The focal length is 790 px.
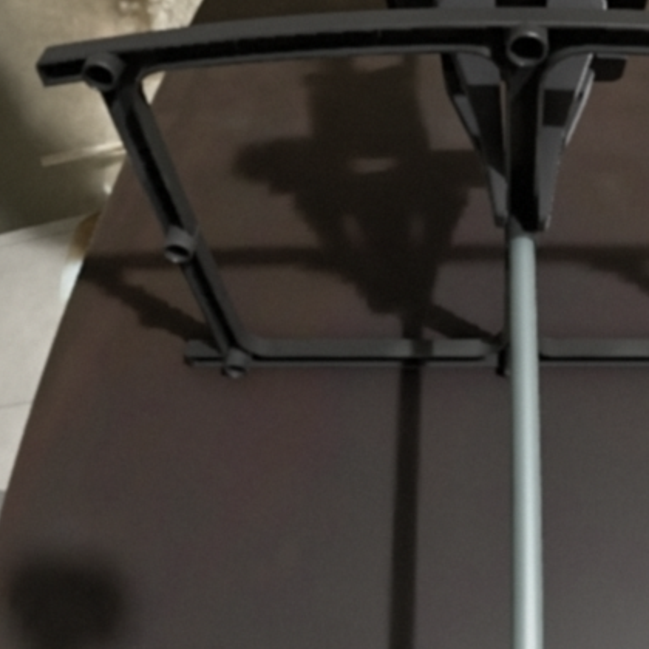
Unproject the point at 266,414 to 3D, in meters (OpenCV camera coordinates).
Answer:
(-0.026, 0.040, 0.353)

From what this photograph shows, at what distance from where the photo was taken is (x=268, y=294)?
0.40m

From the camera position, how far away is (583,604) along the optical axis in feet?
0.90

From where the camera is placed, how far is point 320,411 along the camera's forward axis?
0.35m

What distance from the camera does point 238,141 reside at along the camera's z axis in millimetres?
475

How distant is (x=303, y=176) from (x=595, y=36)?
25.2cm

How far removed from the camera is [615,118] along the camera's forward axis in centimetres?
43.4

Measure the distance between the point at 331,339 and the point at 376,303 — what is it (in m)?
0.03

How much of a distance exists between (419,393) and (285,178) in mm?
165

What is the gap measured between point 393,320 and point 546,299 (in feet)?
0.24

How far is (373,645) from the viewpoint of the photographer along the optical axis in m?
0.28

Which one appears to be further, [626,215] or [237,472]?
[626,215]

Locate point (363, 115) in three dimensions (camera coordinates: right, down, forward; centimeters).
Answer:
(2.1, -12.6, 47.0)

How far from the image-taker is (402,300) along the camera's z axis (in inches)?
14.87

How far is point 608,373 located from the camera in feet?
1.09

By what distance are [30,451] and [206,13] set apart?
0.37 meters

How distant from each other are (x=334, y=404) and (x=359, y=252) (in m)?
0.09

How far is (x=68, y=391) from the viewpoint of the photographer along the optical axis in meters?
0.38

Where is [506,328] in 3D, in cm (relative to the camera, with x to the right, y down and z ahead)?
(7.4, 0.1, 31.9)
